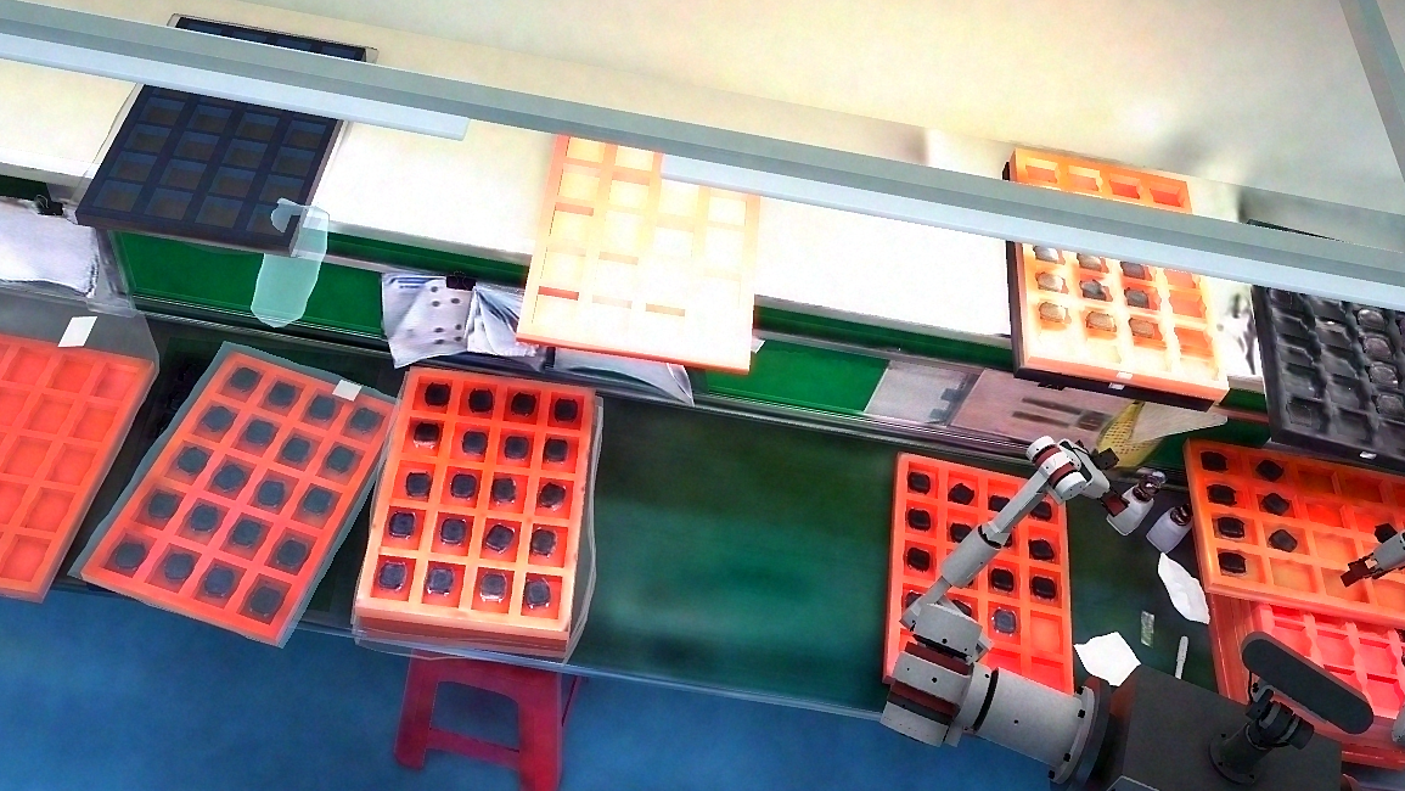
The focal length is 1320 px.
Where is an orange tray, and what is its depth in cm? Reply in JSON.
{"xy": [254, 459], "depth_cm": 231.5}
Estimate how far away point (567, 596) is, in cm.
217.3
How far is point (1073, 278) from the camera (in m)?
2.219
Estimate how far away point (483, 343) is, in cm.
239.8
